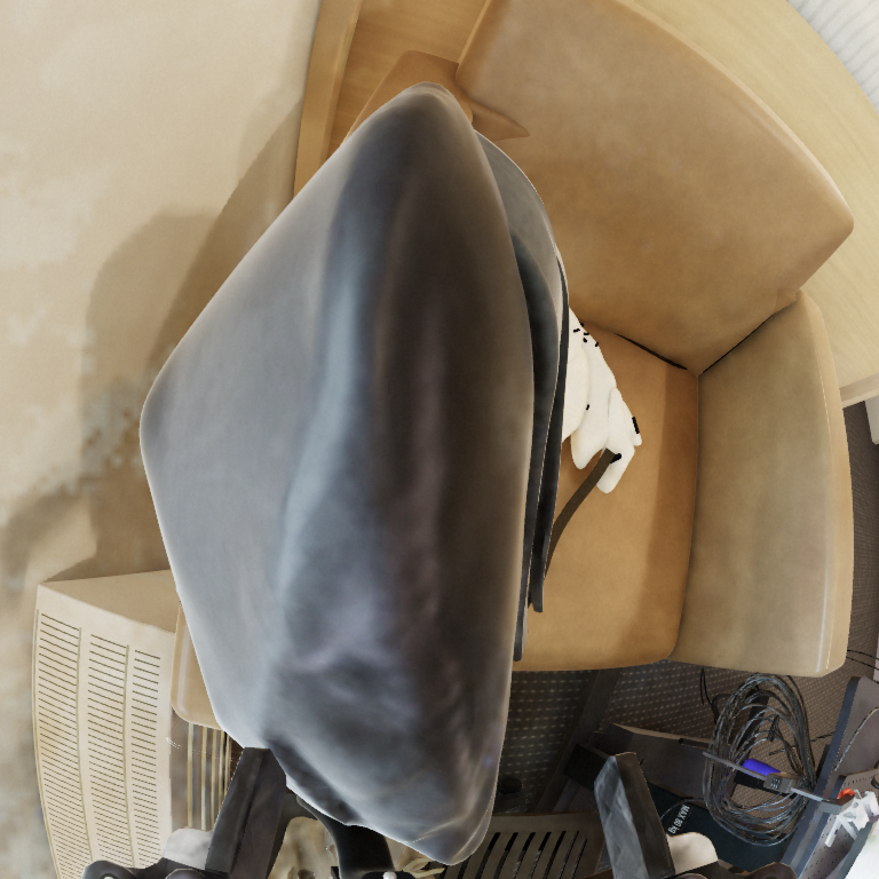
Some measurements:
wrist camera vertical offset from the tool axis to the spot at (214, 333)
Report lengths in cm.
Answer: up by 10.1 centimetres
is the spot at (121, 689) on the gripper's right side
Answer: no
Does the spot at (84, 189) appear on the left or right relative to the tool tip?
Answer: left
